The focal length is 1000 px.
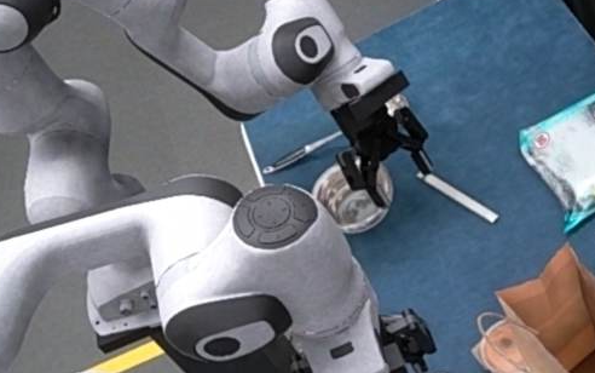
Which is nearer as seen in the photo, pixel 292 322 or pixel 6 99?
pixel 292 322

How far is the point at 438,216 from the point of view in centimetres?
157.2

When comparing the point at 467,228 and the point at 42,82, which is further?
the point at 467,228

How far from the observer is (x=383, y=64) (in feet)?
4.501

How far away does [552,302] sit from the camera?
1212 millimetres

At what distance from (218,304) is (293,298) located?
0.065 m

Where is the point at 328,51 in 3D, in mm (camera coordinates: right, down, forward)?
(42, -182, 1348)

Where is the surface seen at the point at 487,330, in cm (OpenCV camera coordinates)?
(25.5, 19.2, 136.6)

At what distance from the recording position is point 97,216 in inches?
36.38

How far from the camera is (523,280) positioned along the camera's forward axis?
1.457 meters

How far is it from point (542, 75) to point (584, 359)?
0.511 meters

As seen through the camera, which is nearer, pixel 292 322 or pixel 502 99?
pixel 292 322

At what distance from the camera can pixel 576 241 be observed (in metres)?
1.463

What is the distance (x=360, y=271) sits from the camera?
3.021ft

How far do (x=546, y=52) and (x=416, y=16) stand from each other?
0.878 ft

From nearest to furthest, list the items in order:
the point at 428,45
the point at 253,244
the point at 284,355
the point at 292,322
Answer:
the point at 253,244 < the point at 292,322 < the point at 428,45 < the point at 284,355

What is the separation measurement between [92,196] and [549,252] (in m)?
0.657

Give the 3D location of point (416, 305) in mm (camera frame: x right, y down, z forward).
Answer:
(175, 175, 1494)

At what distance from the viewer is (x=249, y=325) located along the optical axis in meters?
0.853

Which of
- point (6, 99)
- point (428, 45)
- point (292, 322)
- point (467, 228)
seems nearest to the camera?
point (292, 322)

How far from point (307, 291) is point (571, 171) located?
75.4 cm

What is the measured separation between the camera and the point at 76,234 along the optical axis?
0.912 m

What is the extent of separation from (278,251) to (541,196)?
80.6 cm
